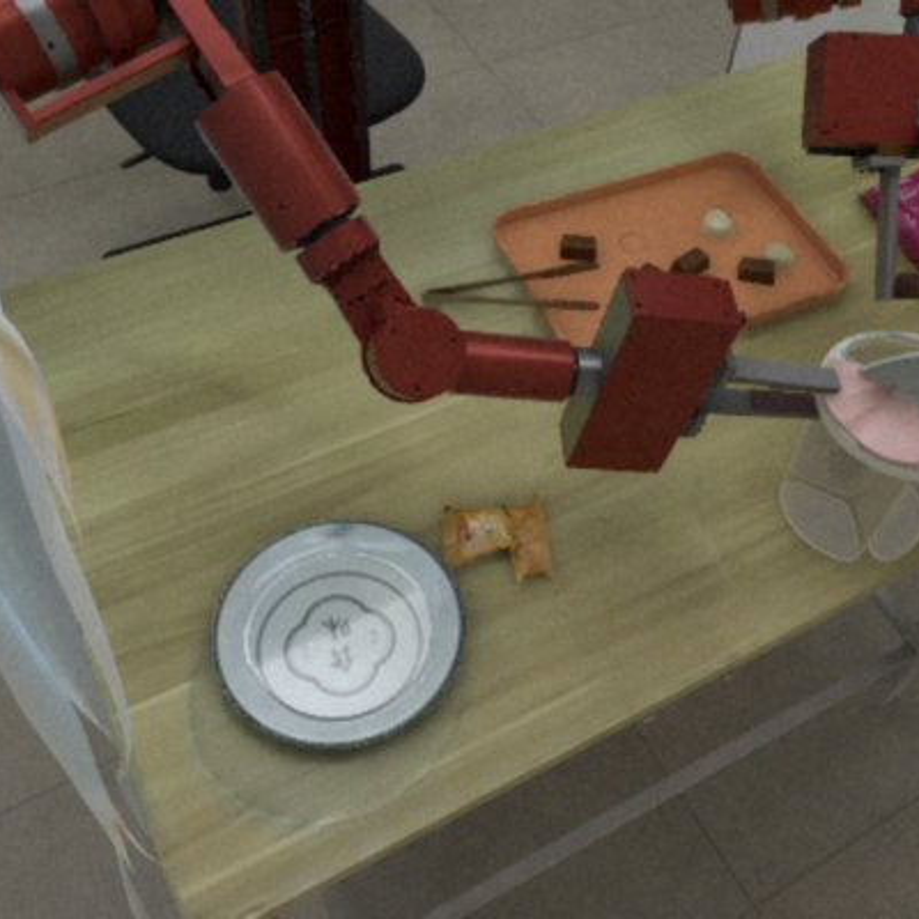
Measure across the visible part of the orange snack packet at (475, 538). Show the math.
True size ≈ 5.4 cm
Endpoints: (443, 538), (512, 538)
Apparent size = 512 − 443 = 69 px
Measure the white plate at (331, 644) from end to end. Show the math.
True size ≈ 18.5 cm
Endpoints: (209, 634), (466, 634)
Apparent size = 466 − 209 = 257 px
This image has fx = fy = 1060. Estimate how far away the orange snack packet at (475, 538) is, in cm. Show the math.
Distance from the camera = focal length × true size ÷ apparent size = 1060 × 5.4 ÷ 69 = 83.0 cm
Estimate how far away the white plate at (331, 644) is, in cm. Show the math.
Distance from the camera = focal length × true size ÷ apparent size = 1060 × 18.5 ÷ 257 = 76.3 cm
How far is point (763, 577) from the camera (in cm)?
84.5
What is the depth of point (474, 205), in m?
1.079
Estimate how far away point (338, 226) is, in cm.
62.5
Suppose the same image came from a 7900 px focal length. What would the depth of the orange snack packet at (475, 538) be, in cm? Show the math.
Distance from the camera = focal length × true size ÷ apparent size = 7900 × 5.4 ÷ 69 = 618.3 cm
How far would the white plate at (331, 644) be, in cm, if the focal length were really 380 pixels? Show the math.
Distance from the camera = focal length × true size ÷ apparent size = 380 × 18.5 ÷ 257 = 27.4 cm
